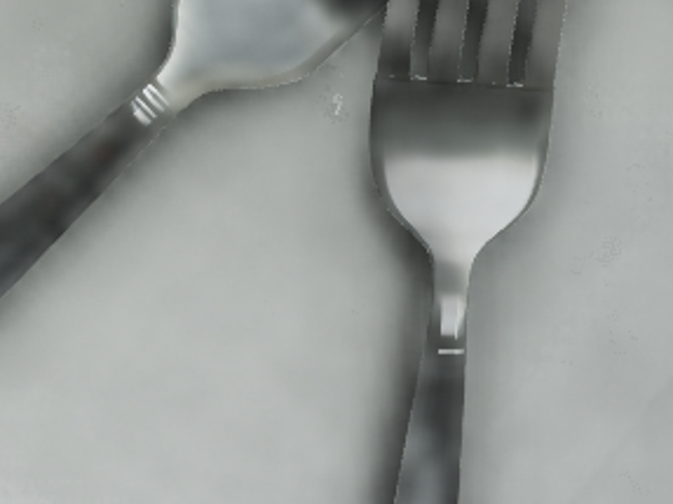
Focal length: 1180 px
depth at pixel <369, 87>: 18.2 centimetres
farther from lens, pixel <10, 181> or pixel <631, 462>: pixel <631, 462>
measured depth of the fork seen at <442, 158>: 18.2 centimetres
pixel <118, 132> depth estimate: 17.0 centimetres
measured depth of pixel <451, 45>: 17.7 centimetres
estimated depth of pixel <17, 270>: 17.6 centimetres
